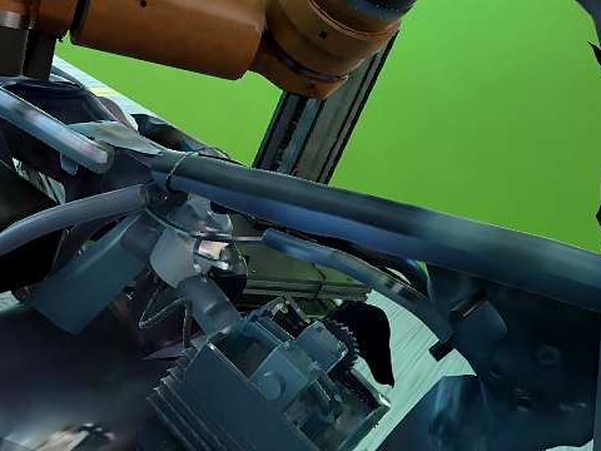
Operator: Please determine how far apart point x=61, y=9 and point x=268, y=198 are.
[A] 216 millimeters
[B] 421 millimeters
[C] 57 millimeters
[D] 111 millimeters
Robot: [A]
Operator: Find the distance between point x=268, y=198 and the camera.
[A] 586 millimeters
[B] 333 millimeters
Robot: [A]
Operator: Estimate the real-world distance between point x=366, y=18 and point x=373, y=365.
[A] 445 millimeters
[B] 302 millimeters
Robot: [A]
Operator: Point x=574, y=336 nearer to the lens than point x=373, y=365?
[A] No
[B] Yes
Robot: [B]
